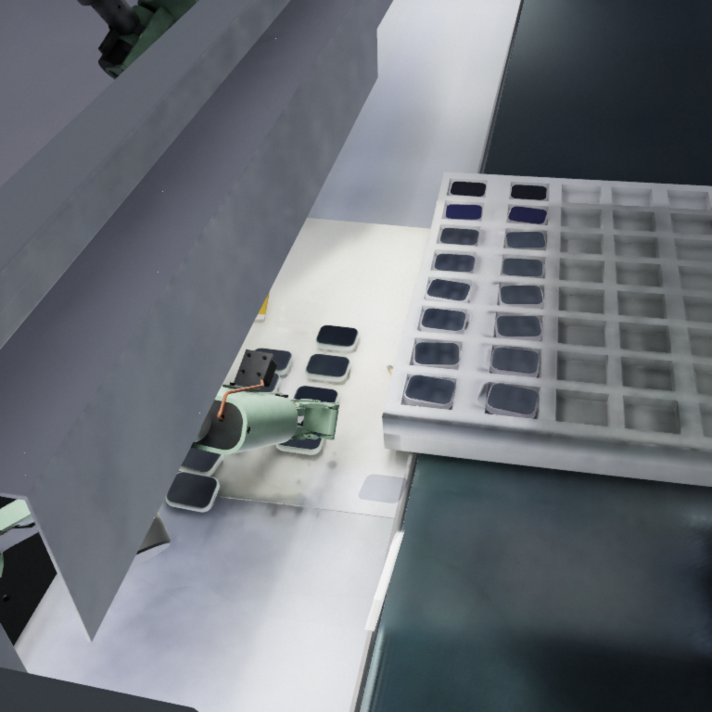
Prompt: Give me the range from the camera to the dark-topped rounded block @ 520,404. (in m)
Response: 0.807 m

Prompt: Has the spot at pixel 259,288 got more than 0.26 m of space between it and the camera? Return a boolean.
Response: True

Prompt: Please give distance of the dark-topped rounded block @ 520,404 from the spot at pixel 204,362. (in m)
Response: 0.428 m

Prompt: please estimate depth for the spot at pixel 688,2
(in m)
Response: 1.804 m

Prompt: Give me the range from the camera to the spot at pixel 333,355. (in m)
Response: 0.979 m

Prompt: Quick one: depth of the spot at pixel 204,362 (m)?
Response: 0.452 m

